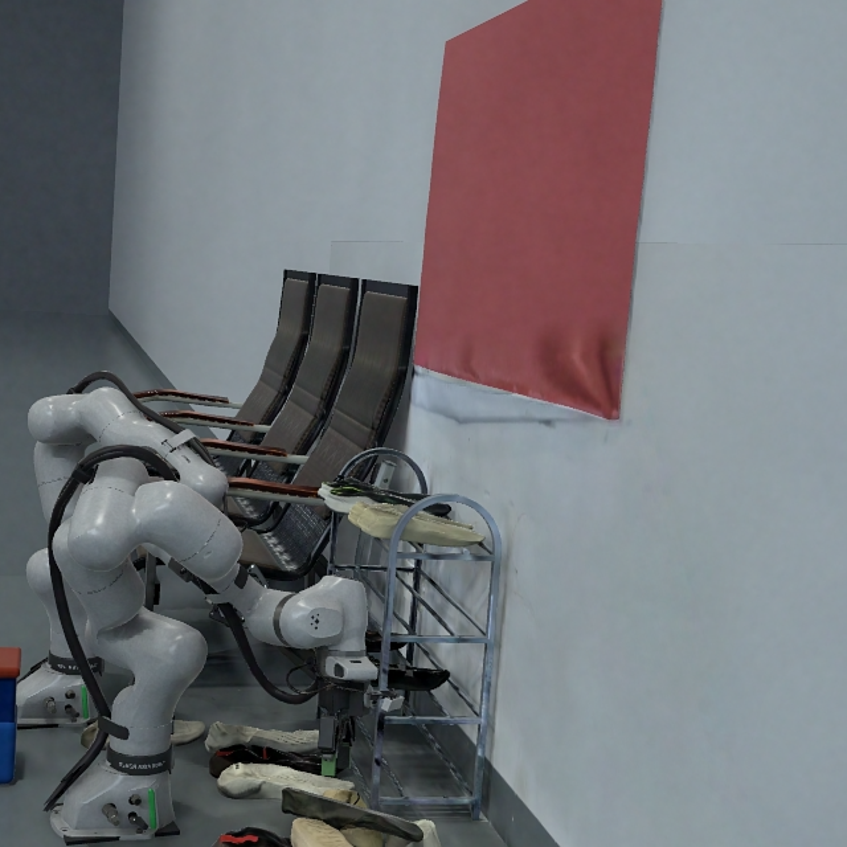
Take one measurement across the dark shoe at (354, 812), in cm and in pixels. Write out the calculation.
Real size ≈ 23.6 cm
Edge pixels: (281, 800), (412, 822)
Apparent size = √((412 - 281)² + (822 - 800)²) = 133 px
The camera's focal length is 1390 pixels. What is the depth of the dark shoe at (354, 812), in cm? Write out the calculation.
Depth = focal length × real size / apparent size = 1390 × 23.6 / 133 = 246.6 cm
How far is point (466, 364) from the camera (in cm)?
286.8
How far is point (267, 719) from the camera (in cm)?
315.7
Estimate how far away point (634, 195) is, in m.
2.108
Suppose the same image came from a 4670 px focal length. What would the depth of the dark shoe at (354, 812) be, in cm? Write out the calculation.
Depth = focal length × real size / apparent size = 4670 × 23.6 / 133 = 828.7 cm
